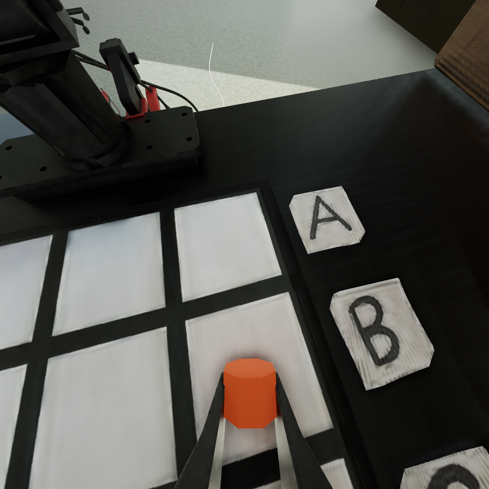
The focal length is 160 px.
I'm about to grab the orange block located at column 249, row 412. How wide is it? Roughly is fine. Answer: Roughly 1 inch.
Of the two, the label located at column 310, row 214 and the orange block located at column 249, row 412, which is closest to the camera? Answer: the orange block
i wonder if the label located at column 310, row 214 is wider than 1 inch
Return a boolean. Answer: True
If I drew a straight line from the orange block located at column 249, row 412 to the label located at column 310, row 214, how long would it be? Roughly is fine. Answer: Somewhere around 6 inches.
